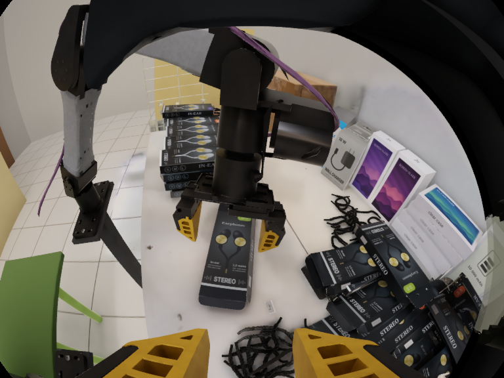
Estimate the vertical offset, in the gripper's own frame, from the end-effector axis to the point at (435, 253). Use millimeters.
91 mm down
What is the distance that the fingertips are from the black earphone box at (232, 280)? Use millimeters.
roughly 240 mm
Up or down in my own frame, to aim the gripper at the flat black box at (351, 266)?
down
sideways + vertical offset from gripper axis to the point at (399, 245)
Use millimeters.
298 mm to the right, 84 mm down
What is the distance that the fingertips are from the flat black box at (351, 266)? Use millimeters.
roughly 317 mm
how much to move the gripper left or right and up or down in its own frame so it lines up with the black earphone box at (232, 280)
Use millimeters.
30 mm to the left, 107 mm down
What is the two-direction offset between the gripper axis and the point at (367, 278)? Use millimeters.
206 mm to the right, 125 mm down
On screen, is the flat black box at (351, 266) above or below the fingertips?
above
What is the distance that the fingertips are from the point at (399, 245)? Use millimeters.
roughly 399 mm
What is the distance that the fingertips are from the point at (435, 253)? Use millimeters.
roughly 423 mm
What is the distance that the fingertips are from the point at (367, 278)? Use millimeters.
roughly 324 mm
